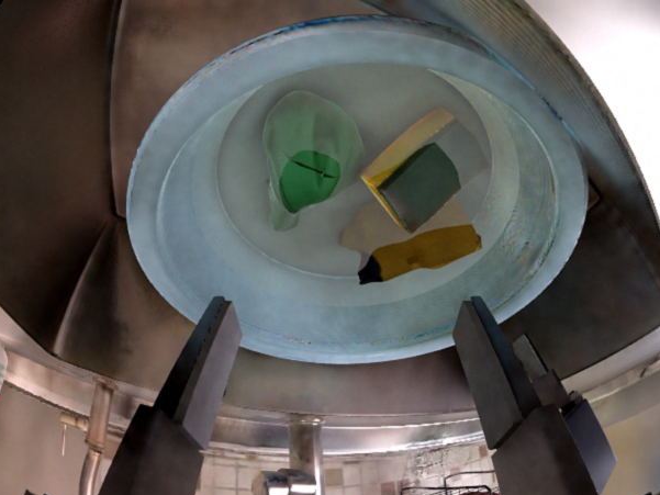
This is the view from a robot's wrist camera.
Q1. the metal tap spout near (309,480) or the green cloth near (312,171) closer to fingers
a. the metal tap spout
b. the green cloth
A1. b. the green cloth

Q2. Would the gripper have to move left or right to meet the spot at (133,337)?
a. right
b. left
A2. b. left

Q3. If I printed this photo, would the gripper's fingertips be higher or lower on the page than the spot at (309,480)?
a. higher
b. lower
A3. a. higher

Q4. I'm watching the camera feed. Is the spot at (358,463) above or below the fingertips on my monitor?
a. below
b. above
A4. a. below

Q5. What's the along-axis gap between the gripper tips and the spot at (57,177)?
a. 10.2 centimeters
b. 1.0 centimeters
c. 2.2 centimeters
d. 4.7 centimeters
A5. a. 10.2 centimeters

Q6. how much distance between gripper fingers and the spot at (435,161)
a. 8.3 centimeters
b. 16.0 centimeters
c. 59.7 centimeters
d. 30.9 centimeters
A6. b. 16.0 centimeters

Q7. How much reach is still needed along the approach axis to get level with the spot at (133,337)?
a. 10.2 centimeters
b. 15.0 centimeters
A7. a. 10.2 centimeters

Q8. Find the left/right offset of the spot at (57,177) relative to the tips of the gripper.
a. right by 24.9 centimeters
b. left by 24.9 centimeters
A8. b. left by 24.9 centimeters

